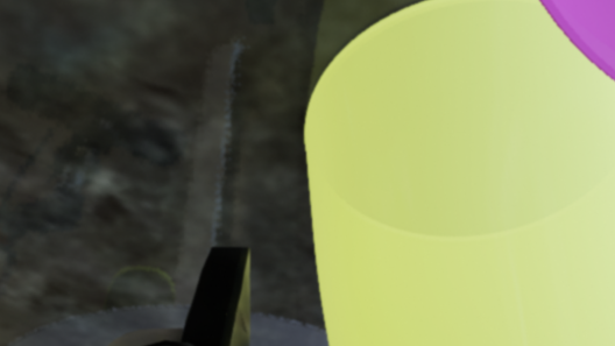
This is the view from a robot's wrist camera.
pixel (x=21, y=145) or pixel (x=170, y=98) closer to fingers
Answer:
pixel (x=170, y=98)
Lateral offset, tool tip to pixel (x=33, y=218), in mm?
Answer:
left by 102
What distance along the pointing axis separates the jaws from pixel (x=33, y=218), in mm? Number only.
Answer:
44
